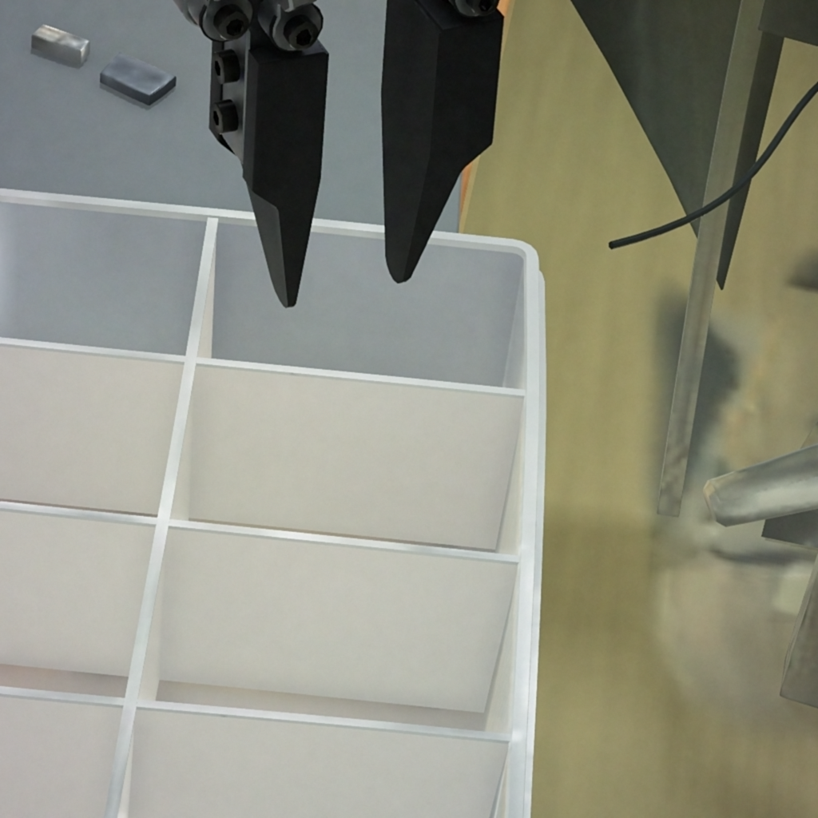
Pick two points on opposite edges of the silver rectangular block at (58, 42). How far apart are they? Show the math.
Actual span ≈ 1.4 cm
Opposite edges: (32, 34), (89, 53)
Apparent span = √((89 − 32)² + (53 − 34)²) = 60 px
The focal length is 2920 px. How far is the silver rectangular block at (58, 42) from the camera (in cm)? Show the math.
Depth = focal length × actual span ÷ apparent span = 2920 × 1.4 ÷ 60 = 68.1 cm
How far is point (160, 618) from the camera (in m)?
0.527
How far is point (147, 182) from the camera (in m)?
0.662
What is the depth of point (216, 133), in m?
0.507
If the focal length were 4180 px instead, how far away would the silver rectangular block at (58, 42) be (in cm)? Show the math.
Depth = focal length × actual span ÷ apparent span = 4180 × 1.4 ÷ 60 = 97.5 cm
